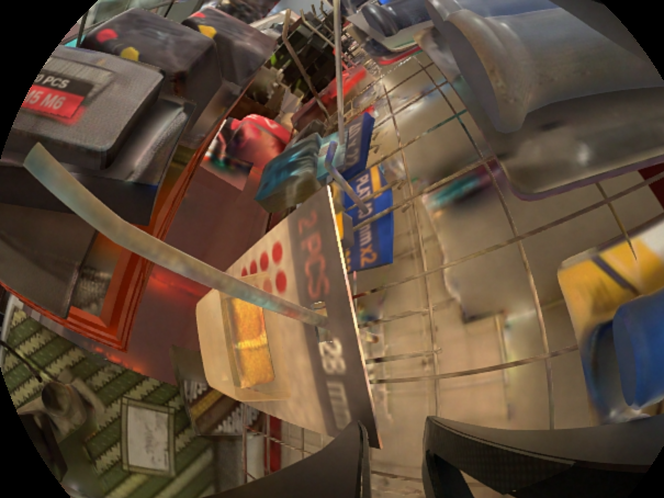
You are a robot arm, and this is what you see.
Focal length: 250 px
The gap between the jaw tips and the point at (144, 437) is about 0.31 m.
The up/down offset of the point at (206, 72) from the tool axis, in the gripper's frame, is 0.20 m up.
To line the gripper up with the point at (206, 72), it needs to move 0.12 m to the left.
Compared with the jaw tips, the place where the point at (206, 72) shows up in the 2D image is higher.
